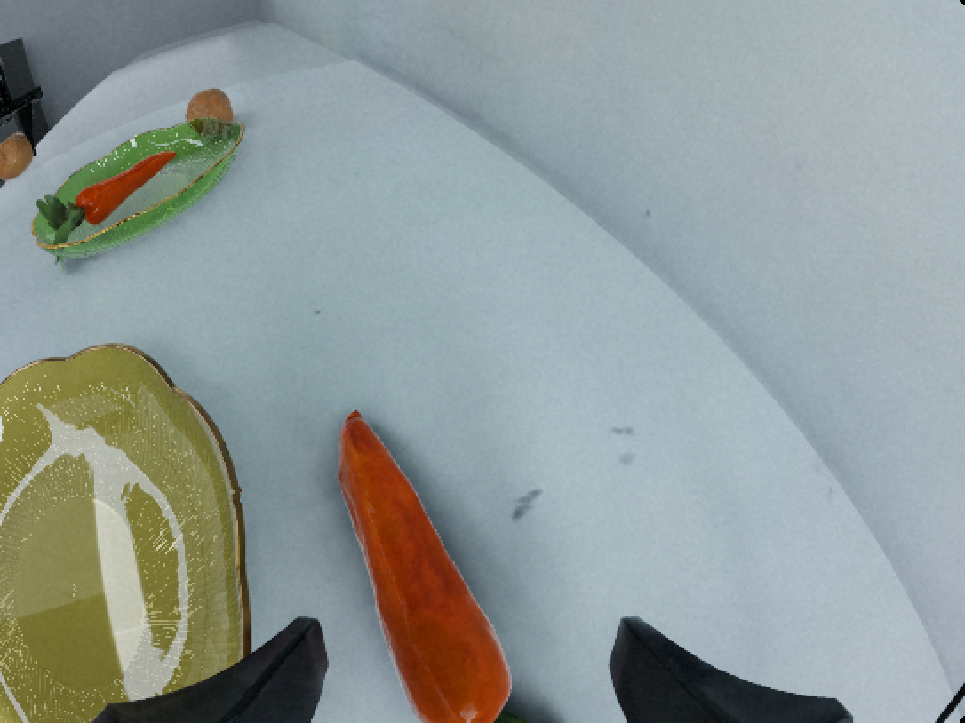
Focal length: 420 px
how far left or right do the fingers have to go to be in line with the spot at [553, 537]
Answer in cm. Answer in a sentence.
The side offset from the fingertips to the spot at [553, 537] works out to 3.8 cm right.
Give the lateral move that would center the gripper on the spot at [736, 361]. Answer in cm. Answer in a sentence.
The left/right gap between the gripper fingers and the spot at [736, 361] measures 18.2 cm right.
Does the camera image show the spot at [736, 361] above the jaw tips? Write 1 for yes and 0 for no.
1.
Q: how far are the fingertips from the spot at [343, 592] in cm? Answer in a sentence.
From the fingertips, the distance to the spot at [343, 592] comes to 7.3 cm.
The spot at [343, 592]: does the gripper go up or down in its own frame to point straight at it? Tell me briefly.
Shift down.
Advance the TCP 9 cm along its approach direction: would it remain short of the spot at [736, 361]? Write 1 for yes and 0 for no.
1
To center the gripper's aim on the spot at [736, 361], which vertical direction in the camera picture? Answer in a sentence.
In the wrist camera frame, the gripper points at the spot at [736, 361] by going up.
